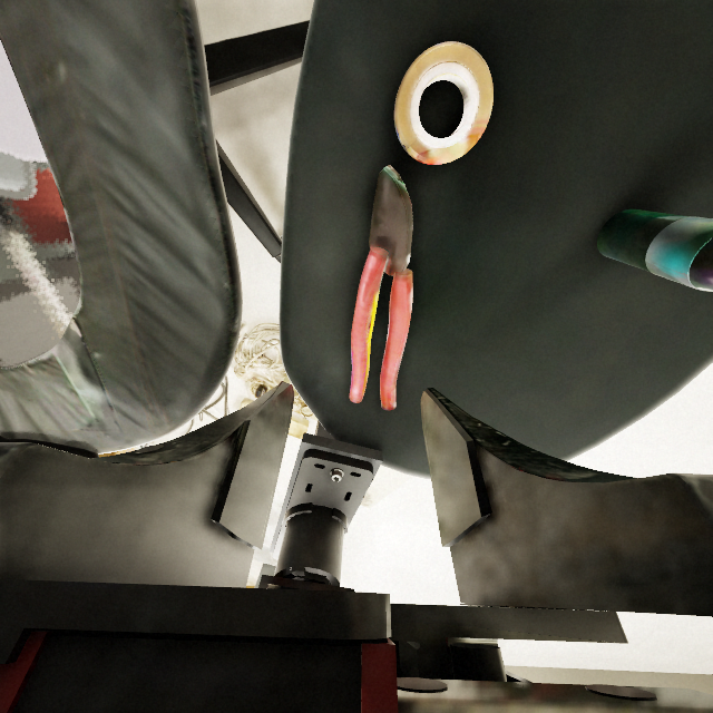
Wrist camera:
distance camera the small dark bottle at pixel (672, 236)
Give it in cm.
approximately 15.2 centimeters

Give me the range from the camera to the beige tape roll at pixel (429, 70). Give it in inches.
approximately 6.0 inches

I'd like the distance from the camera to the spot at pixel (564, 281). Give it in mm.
approximately 218 millimeters

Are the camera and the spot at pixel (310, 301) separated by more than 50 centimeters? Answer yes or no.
no

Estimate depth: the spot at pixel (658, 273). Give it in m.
approximately 0.163 meters

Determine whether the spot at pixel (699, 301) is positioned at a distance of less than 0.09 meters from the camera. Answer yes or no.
no

